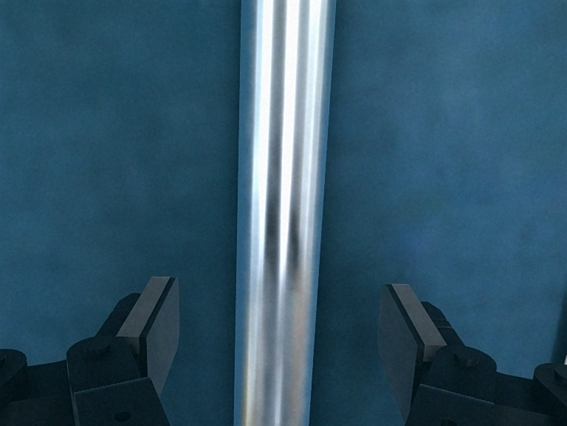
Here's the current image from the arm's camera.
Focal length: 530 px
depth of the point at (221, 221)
193 mm.
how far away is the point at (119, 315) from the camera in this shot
133 mm.
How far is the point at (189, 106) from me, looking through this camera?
181 mm.
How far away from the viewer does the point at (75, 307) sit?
201 mm.
